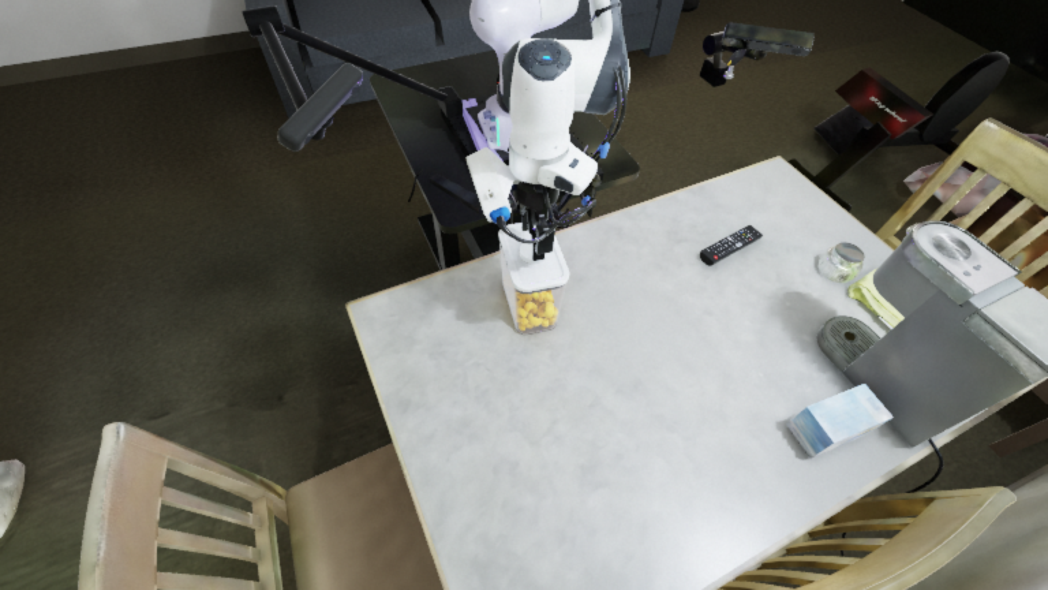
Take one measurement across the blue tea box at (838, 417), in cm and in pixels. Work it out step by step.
Actual size ≈ 8.7 cm
Endpoints: (829, 397), (849, 442)
Size in the image = √((849 − 829)² + (442 − 397)²) = 49 px
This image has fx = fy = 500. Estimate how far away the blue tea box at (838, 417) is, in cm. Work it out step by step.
Depth = focal length × actual size ÷ size in the image = 500 × 8.7 ÷ 49 = 88.8 cm
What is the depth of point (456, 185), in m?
1.296
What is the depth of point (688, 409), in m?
0.929
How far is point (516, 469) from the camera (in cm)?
85.2
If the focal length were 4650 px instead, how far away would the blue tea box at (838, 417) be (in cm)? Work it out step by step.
Depth = focal length × actual size ÷ size in the image = 4650 × 8.7 ÷ 49 = 825.6 cm
